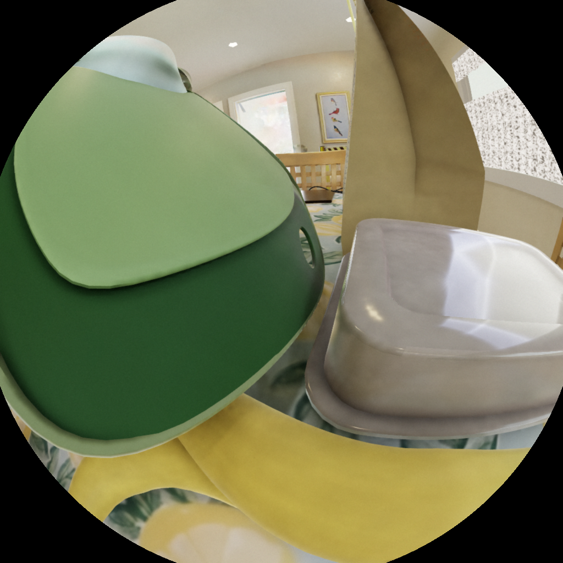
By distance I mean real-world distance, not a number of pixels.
Euclidean the spot at pixel (459, 214)–the spot at pixel (196, 106) ... 27 cm
distance between the spot at pixel (266, 170) and the spot at pixel (334, 205) ... 38 cm
the spot at pixel (459, 214)-the spot at pixel (276, 302) closer to camera ... The spot at pixel (276, 302)
